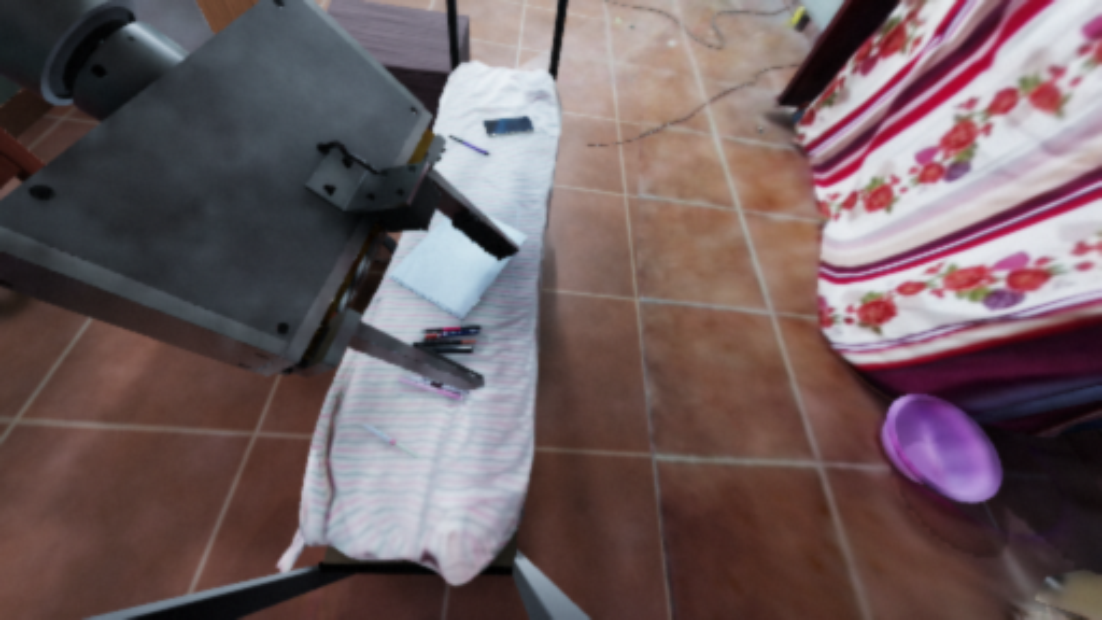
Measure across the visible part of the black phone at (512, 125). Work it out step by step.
Real size ≈ 15.5 cm
Edges: (484, 129), (531, 124)
Size in the image = sqrt((531 - 484)^2 + (129 - 124)^2) = 47 px
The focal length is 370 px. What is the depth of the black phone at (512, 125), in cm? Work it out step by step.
Depth = focal length * real size / size in the image = 370 * 15.5 / 47 = 122.0 cm
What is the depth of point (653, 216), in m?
1.797
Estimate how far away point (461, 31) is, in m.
1.592
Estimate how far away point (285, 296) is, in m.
0.145
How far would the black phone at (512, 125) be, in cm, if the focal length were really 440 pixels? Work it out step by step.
Depth = focal length * real size / size in the image = 440 * 15.5 / 47 = 145.1 cm
